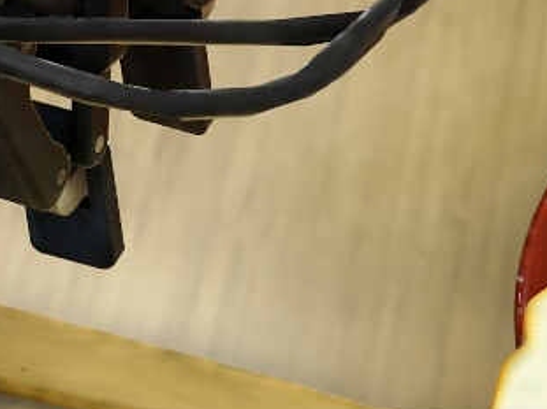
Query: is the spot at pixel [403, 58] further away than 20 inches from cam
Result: Yep.
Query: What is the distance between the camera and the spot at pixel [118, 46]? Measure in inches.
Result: 29
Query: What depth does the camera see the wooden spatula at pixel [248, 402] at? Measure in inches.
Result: 32
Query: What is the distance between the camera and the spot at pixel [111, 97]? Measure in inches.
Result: 23
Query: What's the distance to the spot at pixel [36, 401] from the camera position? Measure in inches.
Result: 33
